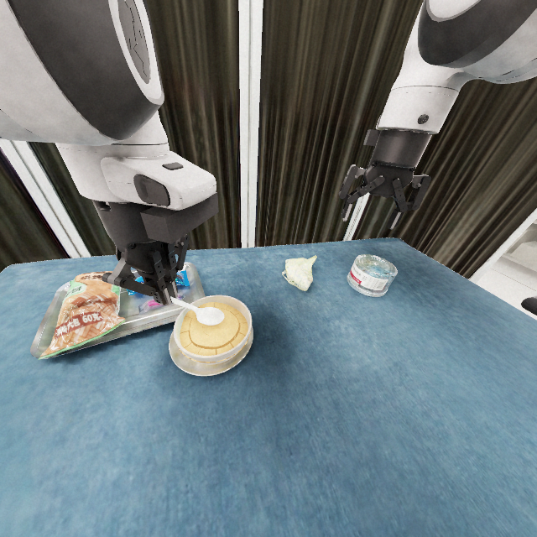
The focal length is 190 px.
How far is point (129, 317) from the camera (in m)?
0.347
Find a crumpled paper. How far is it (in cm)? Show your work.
Pixel: (296, 273)
Edge pixels: (285, 269), (312, 273)
Size in the image = √((312 − 285)² + (273 − 269)²) = 27 px
Real size ≈ 6.9 cm
Distance = focal length × real size ÷ size in the image = 190 × 6.9 ÷ 27 = 48.6 cm
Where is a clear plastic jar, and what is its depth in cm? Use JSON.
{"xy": [381, 278], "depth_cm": 43.0}
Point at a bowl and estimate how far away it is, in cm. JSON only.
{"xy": [232, 300], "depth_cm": 34.1}
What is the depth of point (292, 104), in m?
0.526
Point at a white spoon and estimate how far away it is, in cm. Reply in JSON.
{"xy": [201, 314], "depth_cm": 30.9}
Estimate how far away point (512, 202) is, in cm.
58.3
